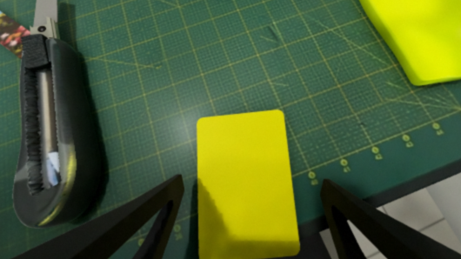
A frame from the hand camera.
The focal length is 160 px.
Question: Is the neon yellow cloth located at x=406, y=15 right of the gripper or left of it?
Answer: Right

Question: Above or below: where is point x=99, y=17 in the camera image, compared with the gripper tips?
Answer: Above

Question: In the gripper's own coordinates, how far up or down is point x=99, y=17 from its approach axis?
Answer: Up: 4.2 in

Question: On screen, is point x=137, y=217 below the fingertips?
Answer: Yes

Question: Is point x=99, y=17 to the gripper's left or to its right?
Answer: Left

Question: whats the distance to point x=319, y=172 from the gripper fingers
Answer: 2.0 in

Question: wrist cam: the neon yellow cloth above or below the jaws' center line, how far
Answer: Up: 4.1 in

